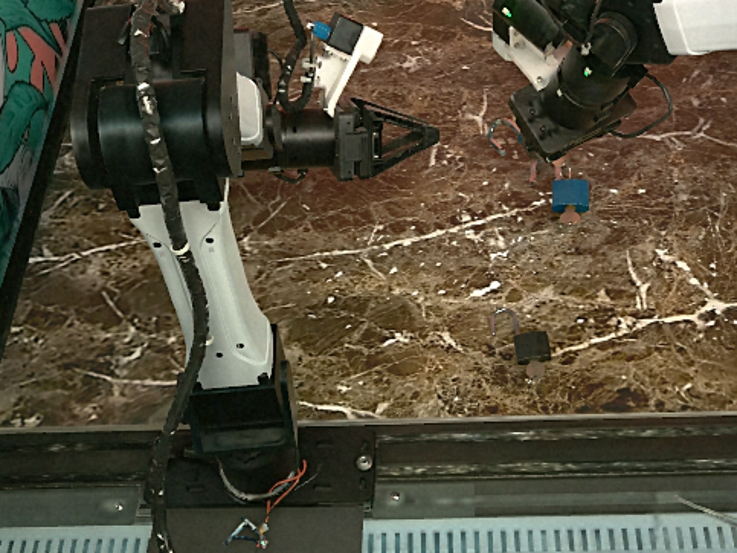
Range to the black padlock near (525, 353) in cm? Answer in JSON.
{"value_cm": 95.0}
Is the blue padlock near (569, 196) less than 50 cm away from where the picture was taken? Answer in JSON.
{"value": false}
Is the surface at (205, 434) less than 100 cm out from the lens? Answer in JSON.
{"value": true}
Tell me by how much the surface at (302, 205) is farther from the camera than the surface at (600, 126). Use cm. Answer in JSON.
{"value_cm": 17.5}
I want to know how far the surface at (145, 232) is from the camera. Use cm. Answer in JSON.
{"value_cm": 67.0}
Is the distance from the camera to the surface at (292, 515) smaller than the distance from the camera to the surface at (450, 124)? Answer in JSON.
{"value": true}
